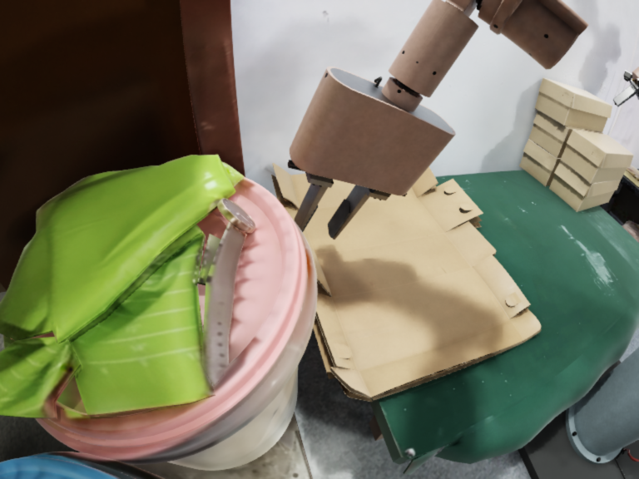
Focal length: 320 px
Operator: Between the cardboard box @ (582,104) and the wristwatch @ (212,266), which is at greater depth? Return JSON.
Robot: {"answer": "cardboard box"}
Operator: how far between the wristwatch @ (212,266) and the green plastic bag @ (101,292)
[inches] Return JSON.
Robot: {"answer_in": 3.2}
Operator: The spot at pixel (408,161) is how far from the cardboard box @ (582,104), in inches? Return JSON.
Robot: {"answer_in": 25.9}
Operator: Which of the green plastic bag @ (101,292) and the spot at pixel (104,173) is the camera farther from? Return JSON.
Robot: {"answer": "spot at pixel (104,173)"}
Operator: The spot at pixel (274,230) — depth, in inches? Return JSON.
Robot: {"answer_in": 10.5}
Operator: What is the distance between the camera and the spot at pixel (408,161), in inches? Return JSON.
Robot: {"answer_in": 12.1}
